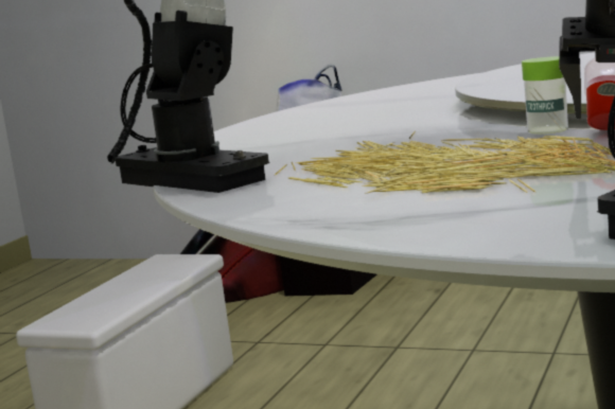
The depth of the clear jar at <549, 94> is 1.107 m.
The clear jar at <549, 94> is approximately 0.046 m in width.
